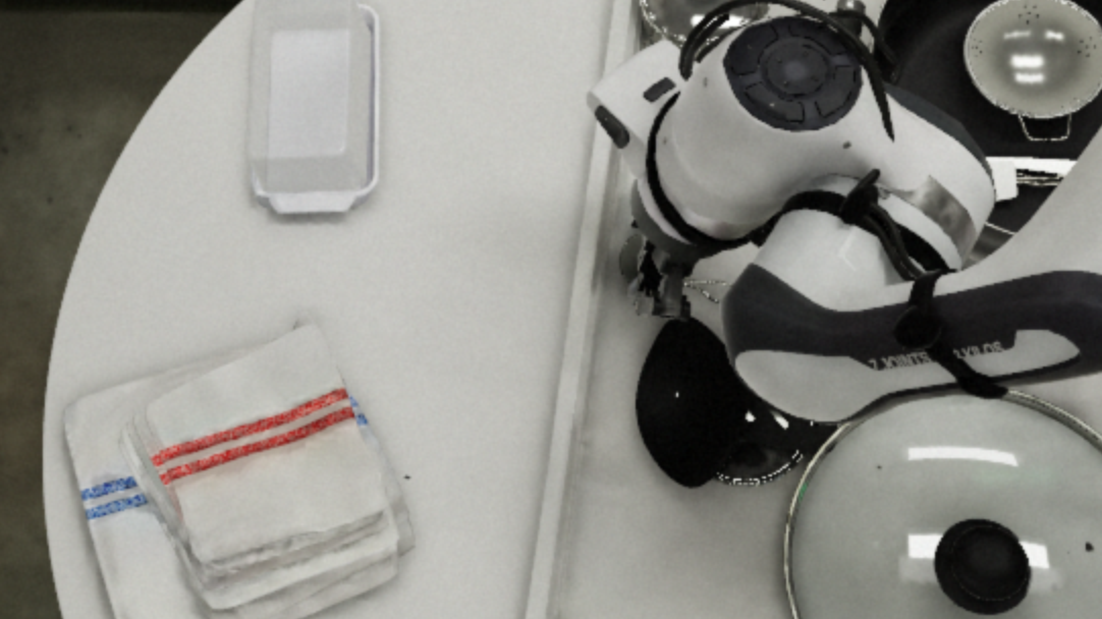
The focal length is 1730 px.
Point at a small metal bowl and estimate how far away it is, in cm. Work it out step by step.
Pixel: (1041, 64)
Edges: (980, 12), (1090, 101)
Apparent size = √((1090 - 980)² + (101 - 12)²) = 141 px
Real size ≈ 9.7 cm
Distance from the camera = focal length · real size / apparent size = 1730 · 9.7 / 141 = 119.0 cm
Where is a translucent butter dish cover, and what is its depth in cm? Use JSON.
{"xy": [331, 74], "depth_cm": 126.8}
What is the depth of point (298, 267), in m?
1.298
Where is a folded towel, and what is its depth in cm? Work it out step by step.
Pixel: (276, 491)
Edges: (209, 370), (319, 590)
Apparent size = √((319 - 209)² + (590 - 370)²) = 246 px
Real size ≈ 17.0 cm
Distance from the camera = focal length · real size / apparent size = 1730 · 17.0 / 246 = 119.6 cm
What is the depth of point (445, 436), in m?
1.232
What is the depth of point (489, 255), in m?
1.277
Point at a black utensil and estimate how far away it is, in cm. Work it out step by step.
Pixel: (683, 440)
Edges: (659, 466), (721, 342)
Apparent size = √((721 - 659)² + (466 - 342)²) = 139 px
Real size ≈ 9.7 cm
Distance from the camera = focal length · real size / apparent size = 1730 · 9.7 / 139 = 120.7 cm
